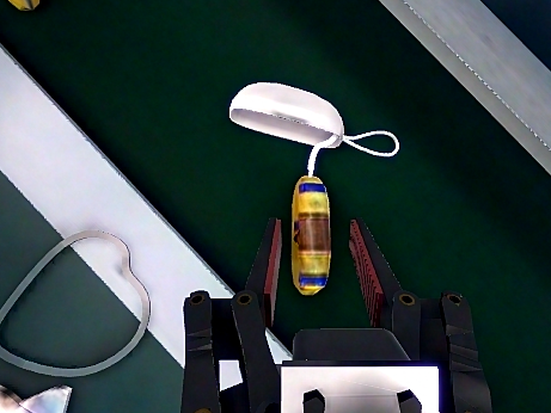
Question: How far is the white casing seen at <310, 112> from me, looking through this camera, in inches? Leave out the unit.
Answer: 8

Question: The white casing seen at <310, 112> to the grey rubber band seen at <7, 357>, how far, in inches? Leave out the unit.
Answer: 9

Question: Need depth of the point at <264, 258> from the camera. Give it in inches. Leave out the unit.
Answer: 6

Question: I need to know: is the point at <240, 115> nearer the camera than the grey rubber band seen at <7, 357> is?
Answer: nope

